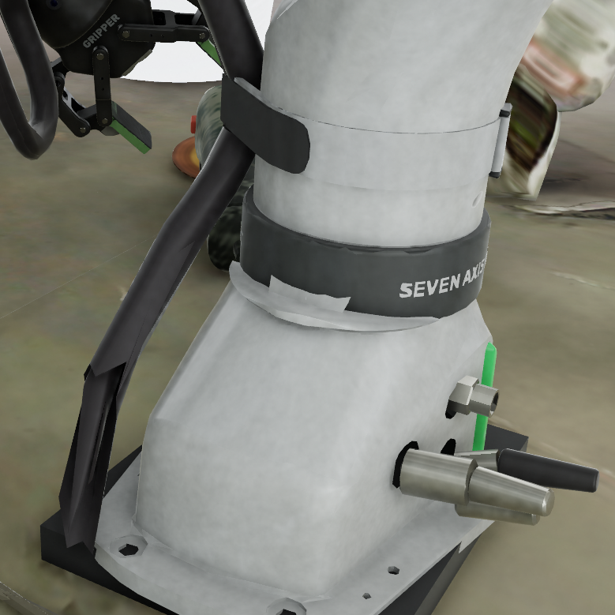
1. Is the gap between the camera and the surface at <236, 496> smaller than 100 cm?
yes
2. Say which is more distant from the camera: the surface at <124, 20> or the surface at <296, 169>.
The surface at <124, 20>, by depth.
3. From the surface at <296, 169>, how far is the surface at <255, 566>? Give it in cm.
About 17.0 cm apart.
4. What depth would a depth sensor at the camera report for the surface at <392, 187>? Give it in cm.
Maybe 46.3 cm.
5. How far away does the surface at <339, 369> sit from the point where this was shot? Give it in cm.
That's 47.2 cm.
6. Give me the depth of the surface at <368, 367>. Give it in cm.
Approximately 47.5 cm.
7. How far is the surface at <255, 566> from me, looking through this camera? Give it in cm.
Approximately 46.3 cm.
